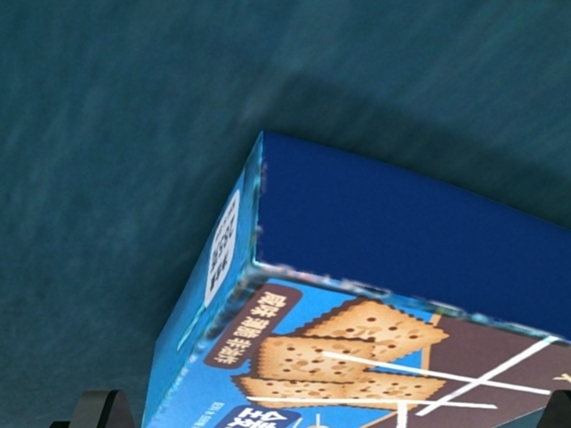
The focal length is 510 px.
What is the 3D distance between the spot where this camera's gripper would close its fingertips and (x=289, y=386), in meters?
0.08

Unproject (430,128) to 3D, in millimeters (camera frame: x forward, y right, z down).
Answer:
(156, 44, -26)

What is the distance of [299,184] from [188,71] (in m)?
0.04

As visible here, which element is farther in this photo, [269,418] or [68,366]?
[68,366]

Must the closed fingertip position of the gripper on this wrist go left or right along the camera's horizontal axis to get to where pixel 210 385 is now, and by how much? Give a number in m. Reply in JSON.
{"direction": "left", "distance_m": 0.039}

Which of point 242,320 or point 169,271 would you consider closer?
point 242,320

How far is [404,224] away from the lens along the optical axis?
0.15 meters

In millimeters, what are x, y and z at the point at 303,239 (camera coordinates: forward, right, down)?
(135, 5, 7)

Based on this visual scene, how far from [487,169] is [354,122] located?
0.164 feet

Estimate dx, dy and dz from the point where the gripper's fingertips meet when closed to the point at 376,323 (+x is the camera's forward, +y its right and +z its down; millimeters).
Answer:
(38, 16, -6)

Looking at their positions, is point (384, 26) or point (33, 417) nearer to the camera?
point (384, 26)

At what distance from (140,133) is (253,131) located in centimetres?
3.5

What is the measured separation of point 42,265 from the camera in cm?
22.2

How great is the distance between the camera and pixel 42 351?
0.961ft

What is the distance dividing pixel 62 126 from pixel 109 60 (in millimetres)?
32

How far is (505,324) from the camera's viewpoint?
15.0cm

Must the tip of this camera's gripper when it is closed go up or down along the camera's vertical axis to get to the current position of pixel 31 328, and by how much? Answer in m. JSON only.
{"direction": "down", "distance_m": 0.022}

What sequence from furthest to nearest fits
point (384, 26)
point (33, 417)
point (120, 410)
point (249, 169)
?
1. point (33, 417)
2. point (249, 169)
3. point (384, 26)
4. point (120, 410)

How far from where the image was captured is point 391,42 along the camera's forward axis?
133 mm

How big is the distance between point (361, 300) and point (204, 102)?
0.07 meters

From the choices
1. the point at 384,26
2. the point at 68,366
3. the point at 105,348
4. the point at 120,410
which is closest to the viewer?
the point at 120,410

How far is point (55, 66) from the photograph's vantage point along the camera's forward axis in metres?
0.14

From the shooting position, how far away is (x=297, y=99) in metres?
0.15

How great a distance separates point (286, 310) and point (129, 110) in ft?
0.24

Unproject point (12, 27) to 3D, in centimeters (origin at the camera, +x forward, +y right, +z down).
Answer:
(13.2, -7.0, -4.8)

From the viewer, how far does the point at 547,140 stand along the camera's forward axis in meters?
0.16

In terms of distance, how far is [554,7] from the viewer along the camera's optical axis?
0.410ft
